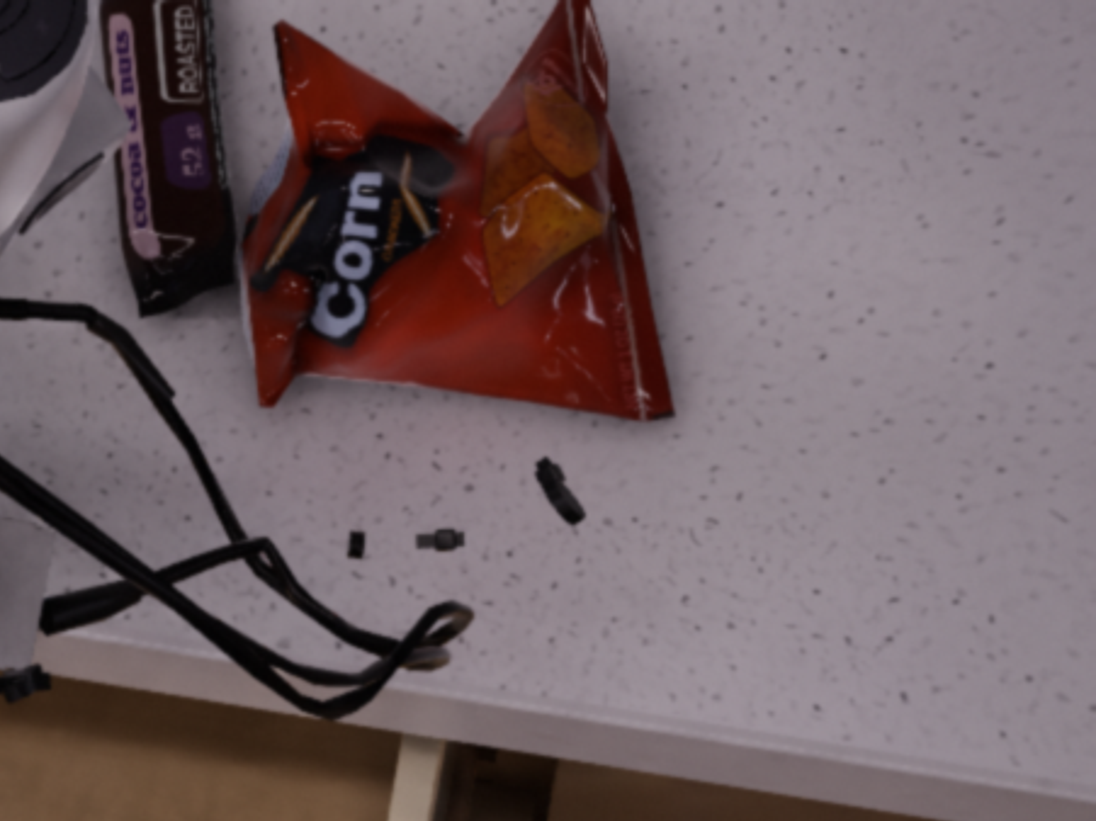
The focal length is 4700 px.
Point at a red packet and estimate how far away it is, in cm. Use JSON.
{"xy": [455, 241], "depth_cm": 140.4}
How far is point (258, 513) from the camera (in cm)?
143.4
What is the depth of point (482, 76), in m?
1.492
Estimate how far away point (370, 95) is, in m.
1.422
